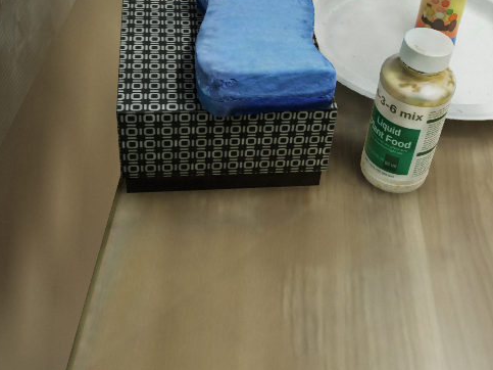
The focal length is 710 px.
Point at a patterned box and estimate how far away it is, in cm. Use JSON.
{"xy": [165, 146], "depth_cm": 36.6}
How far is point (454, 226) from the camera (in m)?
0.406
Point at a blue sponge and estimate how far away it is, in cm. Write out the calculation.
Location: (276, 73)
Opposite edges: (195, 44), (313, 42)
Size in the image = √((313 - 195)² + (44 - 42)²) = 118 px
True size ≈ 6.2 cm
Depth = focal length × true size / size in the image = 710 × 6.2 / 118 = 37.3 cm
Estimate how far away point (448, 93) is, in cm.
37.6
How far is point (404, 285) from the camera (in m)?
0.368
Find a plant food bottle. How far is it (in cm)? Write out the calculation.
Location: (409, 95)
Opposite edges: (370, 116), (439, 134)
Size in the image = √((439 - 370)² + (134 - 116)²) = 71 px
True size ≈ 4.0 cm
Depth = focal length × true size / size in the image = 710 × 4.0 / 71 = 40.0 cm
